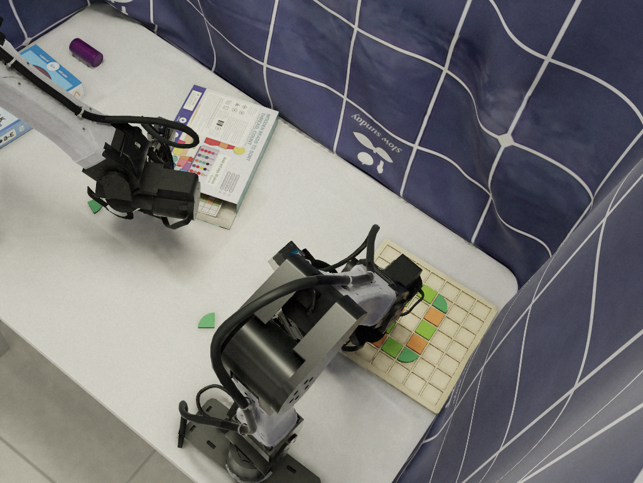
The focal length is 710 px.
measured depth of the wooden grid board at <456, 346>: 1135 mm
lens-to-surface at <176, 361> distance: 1067 mm
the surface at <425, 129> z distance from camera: 1144 mm
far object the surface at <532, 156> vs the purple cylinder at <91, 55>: The purple cylinder at <91, 55>
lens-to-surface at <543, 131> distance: 963 mm
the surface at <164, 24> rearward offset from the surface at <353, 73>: 235 mm
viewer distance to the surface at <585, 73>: 865 mm
